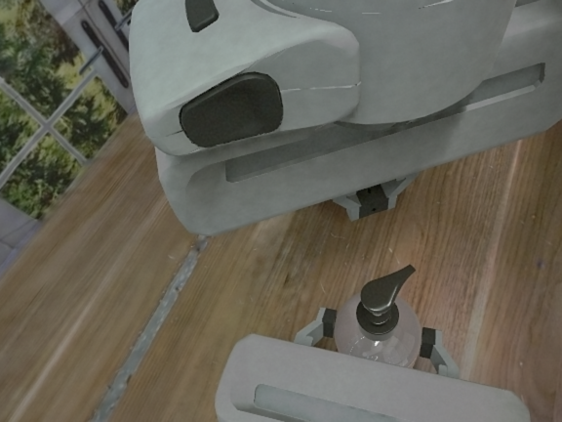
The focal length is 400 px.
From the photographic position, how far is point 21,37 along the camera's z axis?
537 mm

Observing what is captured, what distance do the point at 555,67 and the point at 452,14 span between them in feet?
0.324

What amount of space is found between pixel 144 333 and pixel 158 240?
0.422 feet

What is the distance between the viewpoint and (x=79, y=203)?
63.0 centimetres

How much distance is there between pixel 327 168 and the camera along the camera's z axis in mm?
179

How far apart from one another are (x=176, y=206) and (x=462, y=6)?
0.124 metres

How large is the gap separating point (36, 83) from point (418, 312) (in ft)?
1.924

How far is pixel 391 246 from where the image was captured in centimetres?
49.0

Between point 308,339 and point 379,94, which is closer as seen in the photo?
point 379,94

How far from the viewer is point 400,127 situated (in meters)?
0.171

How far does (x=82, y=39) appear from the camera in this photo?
60.6cm

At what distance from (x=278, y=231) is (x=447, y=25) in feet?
1.458

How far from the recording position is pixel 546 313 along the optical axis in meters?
0.414

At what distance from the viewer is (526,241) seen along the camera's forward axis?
459mm

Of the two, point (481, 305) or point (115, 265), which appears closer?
point (481, 305)

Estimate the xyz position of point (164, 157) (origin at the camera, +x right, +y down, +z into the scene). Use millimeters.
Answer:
(-42, -19, 145)

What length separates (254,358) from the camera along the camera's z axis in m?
0.284

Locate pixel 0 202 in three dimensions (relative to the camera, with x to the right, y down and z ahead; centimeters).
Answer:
(-38.6, -1.1, 56.9)

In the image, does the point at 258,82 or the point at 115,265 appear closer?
the point at 258,82

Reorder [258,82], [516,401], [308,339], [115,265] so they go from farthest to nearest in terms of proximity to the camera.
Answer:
1. [115,265]
2. [308,339]
3. [516,401]
4. [258,82]

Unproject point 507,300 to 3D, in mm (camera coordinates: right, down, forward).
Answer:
(254, 100, 429)

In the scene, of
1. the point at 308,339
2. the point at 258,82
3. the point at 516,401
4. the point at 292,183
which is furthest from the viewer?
the point at 308,339

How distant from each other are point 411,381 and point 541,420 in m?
0.213
